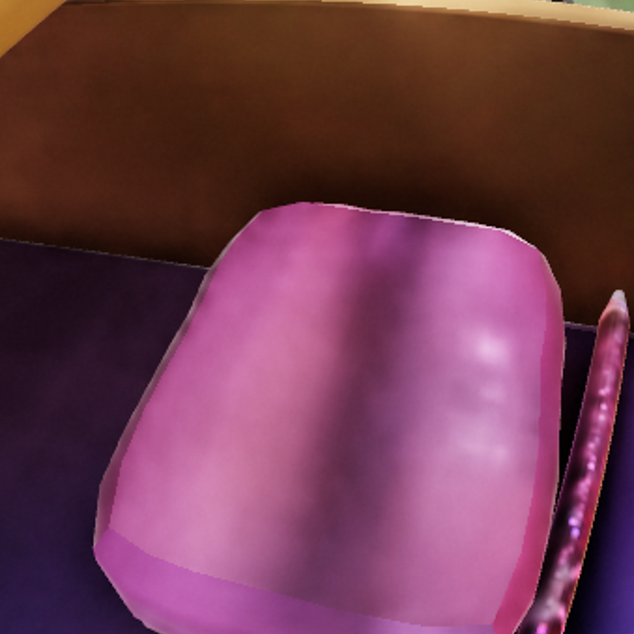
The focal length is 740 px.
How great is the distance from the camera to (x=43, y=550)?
14.9cm

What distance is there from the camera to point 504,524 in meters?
0.113

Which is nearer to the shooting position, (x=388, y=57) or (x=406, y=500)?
(x=406, y=500)

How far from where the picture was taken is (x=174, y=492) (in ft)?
0.389

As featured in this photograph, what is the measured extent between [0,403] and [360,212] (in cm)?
10.3

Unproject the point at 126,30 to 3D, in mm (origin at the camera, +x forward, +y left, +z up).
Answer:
(166, 45, 70)

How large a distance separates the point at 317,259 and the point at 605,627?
3.84 inches

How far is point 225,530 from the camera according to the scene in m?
0.114

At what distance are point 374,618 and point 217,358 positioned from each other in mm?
57

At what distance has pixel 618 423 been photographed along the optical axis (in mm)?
167

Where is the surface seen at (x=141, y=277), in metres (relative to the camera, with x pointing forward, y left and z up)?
(0.208, 0.051, 0.011)

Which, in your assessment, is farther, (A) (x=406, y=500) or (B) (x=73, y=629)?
(B) (x=73, y=629)

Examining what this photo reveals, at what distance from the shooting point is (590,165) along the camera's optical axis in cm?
16.2

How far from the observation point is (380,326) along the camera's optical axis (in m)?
0.142

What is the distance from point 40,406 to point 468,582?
0.118m

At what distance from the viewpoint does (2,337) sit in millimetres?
194

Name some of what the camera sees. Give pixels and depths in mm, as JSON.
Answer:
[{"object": "pink rounded block", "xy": [287, 507], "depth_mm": 116}]
